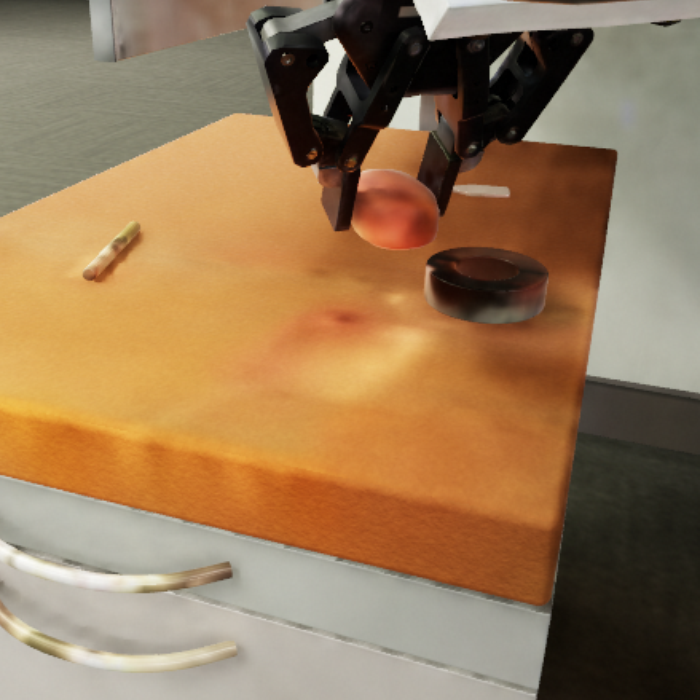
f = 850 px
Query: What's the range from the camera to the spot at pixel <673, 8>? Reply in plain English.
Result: 8.8 inches, roughly.
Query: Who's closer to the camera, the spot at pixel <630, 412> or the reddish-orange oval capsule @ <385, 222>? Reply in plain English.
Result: Closer: the reddish-orange oval capsule @ <385, 222>
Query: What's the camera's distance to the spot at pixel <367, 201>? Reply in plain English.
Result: Around 14.5 inches.
